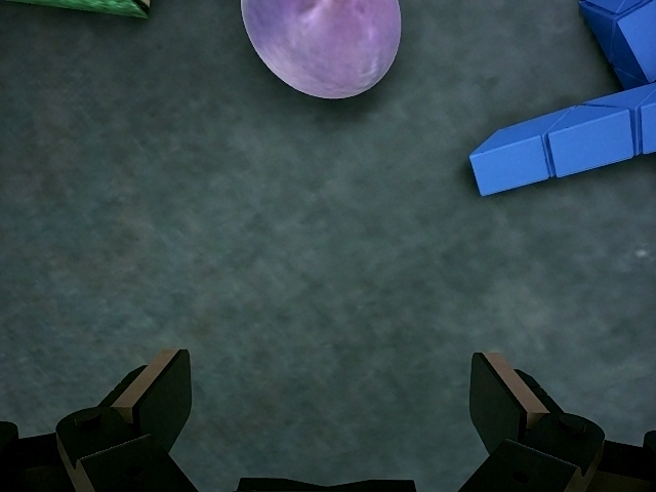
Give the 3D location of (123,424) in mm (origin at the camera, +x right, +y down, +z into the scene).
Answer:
(-42, 37, 99)

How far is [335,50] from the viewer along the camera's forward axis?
0.177 meters

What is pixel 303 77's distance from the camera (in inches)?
7.43

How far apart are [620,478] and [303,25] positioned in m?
0.163

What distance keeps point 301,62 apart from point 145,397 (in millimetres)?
131

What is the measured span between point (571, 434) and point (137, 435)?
0.306ft

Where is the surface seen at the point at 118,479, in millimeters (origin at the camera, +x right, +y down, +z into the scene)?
(-33, 36, 74)

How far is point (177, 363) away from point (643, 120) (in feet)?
0.657

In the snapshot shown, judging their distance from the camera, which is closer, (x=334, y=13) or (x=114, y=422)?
(x=114, y=422)

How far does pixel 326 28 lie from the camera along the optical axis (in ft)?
0.566

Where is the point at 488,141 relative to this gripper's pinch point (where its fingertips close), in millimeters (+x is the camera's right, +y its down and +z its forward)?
(74, -88, 70)

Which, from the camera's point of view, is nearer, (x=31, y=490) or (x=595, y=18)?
(x=31, y=490)

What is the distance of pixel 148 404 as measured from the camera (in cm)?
11.3

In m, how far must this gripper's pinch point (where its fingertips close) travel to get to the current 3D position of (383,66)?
0.121

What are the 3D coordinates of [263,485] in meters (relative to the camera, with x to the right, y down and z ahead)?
(-0.011, 0.042, 0.083)

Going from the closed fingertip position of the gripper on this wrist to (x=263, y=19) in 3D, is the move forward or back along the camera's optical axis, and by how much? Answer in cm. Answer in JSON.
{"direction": "forward", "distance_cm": 2.8}

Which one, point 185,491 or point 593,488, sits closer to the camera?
point 185,491

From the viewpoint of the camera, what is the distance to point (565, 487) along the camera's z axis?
0.073 metres

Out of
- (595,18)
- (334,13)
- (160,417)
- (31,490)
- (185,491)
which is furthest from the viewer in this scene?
(595,18)

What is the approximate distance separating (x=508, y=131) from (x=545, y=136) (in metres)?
0.017

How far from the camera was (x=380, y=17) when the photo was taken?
6.99 inches

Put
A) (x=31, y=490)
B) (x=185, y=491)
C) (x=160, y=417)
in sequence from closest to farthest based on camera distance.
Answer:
(x=185, y=491), (x=31, y=490), (x=160, y=417)

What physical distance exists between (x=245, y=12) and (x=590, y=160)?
160 mm

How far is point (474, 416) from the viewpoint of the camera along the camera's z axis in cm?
14.1

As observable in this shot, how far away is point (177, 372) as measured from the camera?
0.134 metres

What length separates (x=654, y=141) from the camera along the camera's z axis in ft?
0.658

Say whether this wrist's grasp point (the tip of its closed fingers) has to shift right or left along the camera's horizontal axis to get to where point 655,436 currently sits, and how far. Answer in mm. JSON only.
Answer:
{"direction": "right", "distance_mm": 65}
